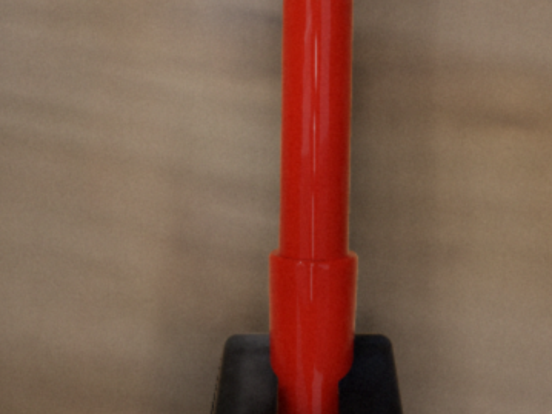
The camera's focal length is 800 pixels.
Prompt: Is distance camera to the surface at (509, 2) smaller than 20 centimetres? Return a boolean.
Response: True

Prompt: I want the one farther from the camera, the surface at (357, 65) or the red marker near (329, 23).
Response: The surface at (357, 65).

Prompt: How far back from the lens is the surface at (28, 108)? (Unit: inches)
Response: 4.2 inches.

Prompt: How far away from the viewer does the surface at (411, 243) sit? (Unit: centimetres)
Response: 11.0 centimetres.

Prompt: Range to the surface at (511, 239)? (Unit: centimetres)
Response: 10.9 centimetres.

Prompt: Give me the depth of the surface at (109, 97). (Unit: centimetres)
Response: 10.7 centimetres.

